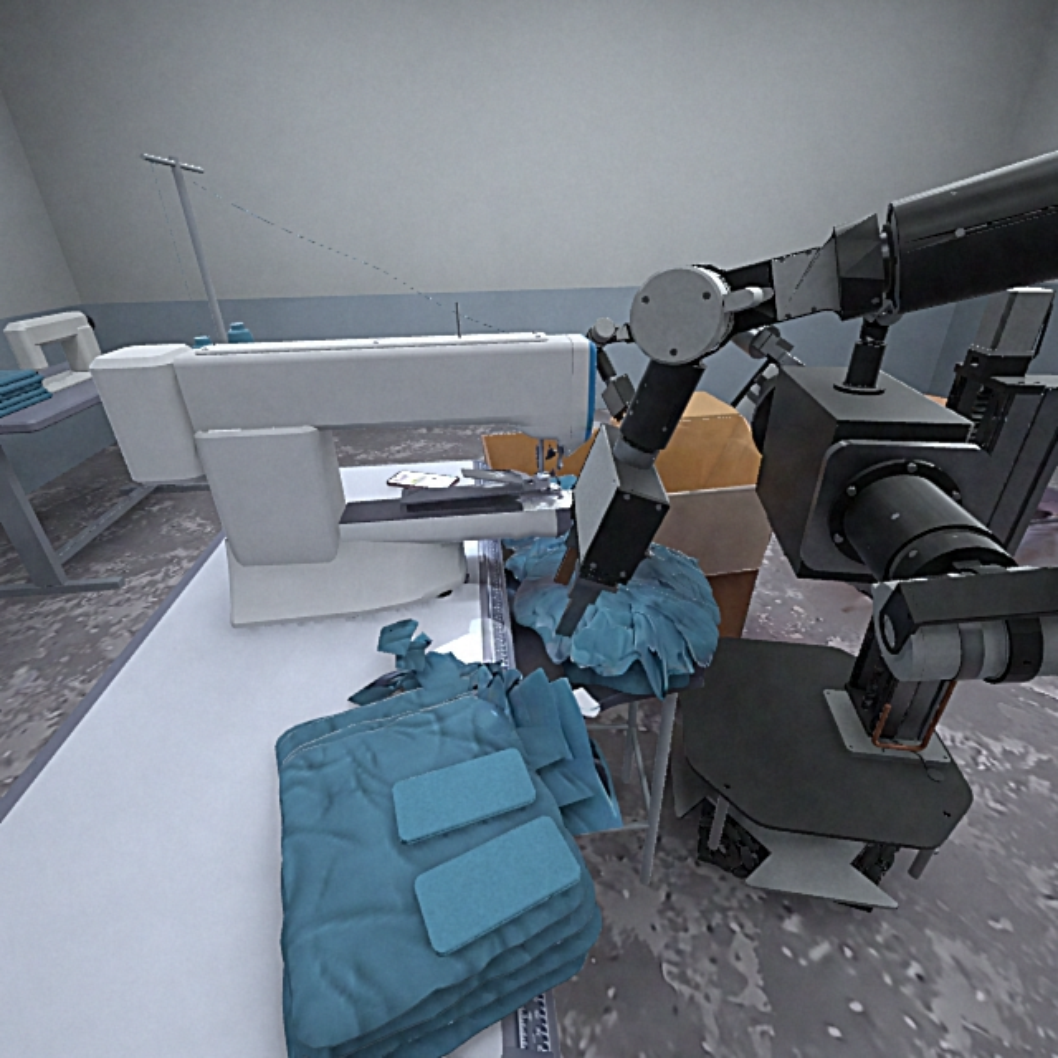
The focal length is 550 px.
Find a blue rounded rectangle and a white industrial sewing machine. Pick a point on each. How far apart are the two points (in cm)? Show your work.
Blue rounded rectangle: pixel (468, 895), depth ≈ 40.3 cm
White industrial sewing machine: pixel (271, 490), depth ≈ 76.7 cm
Gap across the image ≈ 45.2 cm
Depth gap = 76.7 - 40.3 = 36.4 cm
Straight-line distance = sqrt(gap across the image^2 + depth gap^2) = sqrt(45.2^2 + 36.4^2) = 58.0 cm
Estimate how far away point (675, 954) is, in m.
1.08
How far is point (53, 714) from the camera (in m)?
1.66
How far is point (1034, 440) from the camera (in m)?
0.81
